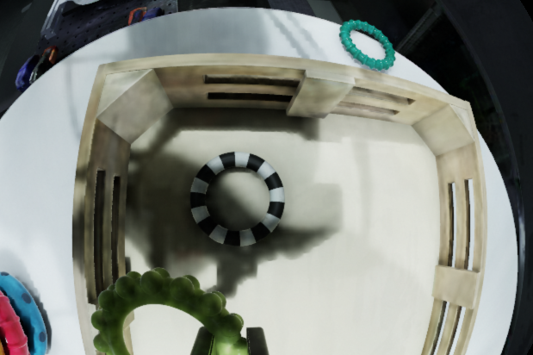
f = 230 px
1. Is the fingertip distance to the green ring at (387, 63) shorter than 35 cm?
[A] Yes
[B] No
[A]
